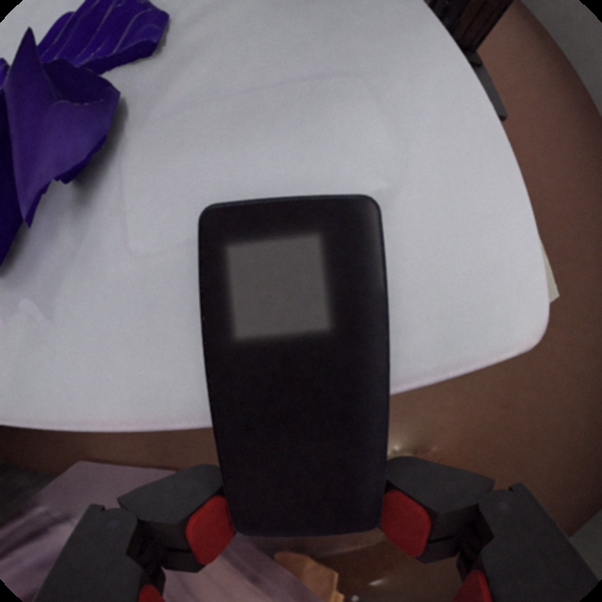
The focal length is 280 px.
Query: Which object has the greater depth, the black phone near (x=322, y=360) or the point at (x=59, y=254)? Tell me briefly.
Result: the point at (x=59, y=254)
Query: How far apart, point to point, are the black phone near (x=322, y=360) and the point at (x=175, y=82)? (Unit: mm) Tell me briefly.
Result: About 201 mm, straight-line.
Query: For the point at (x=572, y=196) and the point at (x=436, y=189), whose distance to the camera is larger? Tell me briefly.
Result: Farther: the point at (x=572, y=196)
